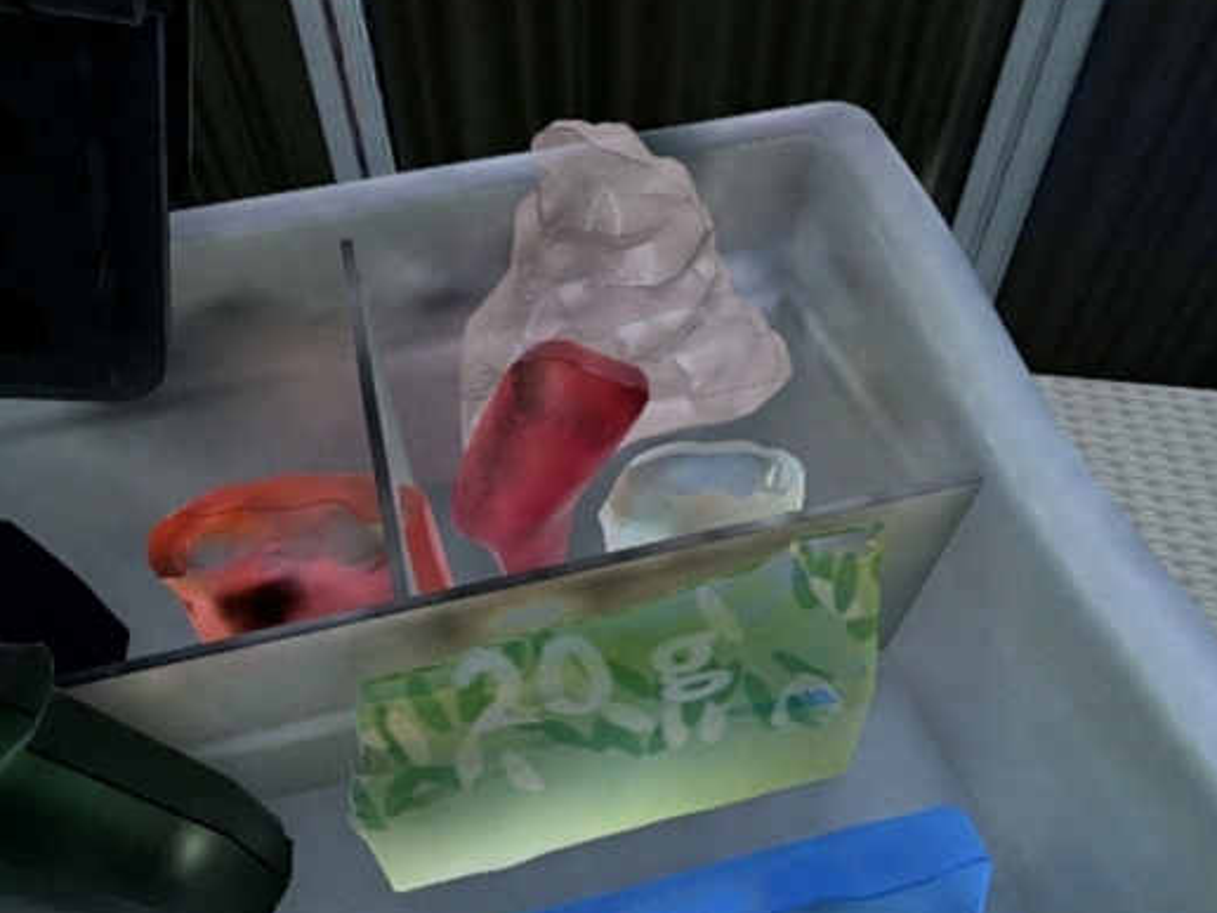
Determine the length of the yellow green printed packet seen at column 765, row 666.
[A] 3 cm
[B] 5 cm
-> B
